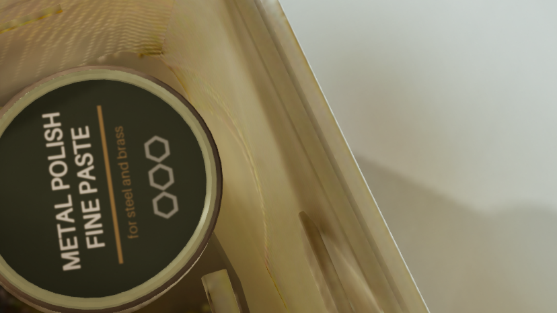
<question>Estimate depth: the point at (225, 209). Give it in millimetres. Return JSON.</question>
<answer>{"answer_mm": 575}</answer>
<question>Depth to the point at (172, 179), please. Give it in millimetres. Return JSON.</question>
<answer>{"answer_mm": 508}</answer>
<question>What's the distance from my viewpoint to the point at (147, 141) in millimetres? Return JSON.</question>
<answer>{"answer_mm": 510}</answer>
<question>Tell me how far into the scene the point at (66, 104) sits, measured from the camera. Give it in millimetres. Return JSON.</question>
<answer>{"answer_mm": 510}</answer>
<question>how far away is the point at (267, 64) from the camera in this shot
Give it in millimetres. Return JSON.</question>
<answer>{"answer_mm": 494}</answer>
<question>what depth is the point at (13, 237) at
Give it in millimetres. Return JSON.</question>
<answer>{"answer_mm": 501}</answer>
